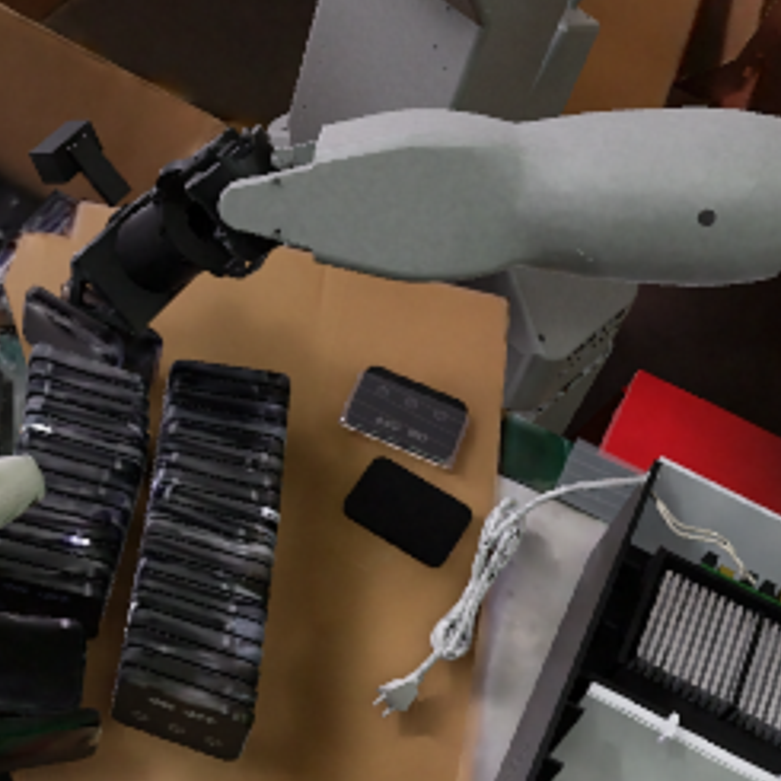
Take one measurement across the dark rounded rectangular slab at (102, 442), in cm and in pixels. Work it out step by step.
Actual span ≈ 8.4 cm
Opposite edges: (29, 417), (145, 457)
Span in the image = √((145 − 29)² + (457 − 417)²) = 123 px
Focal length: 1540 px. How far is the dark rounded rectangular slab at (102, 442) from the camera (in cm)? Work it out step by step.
Distance from the camera = focal length × actual span / span in the image = 1540 × 8.4 / 123 = 105.2 cm
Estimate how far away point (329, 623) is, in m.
1.066
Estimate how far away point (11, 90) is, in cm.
157.3
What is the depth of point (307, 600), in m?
1.073
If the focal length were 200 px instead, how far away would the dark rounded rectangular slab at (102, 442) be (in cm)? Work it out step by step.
Distance from the camera = focal length × actual span / span in the image = 200 × 8.4 / 123 = 13.7 cm
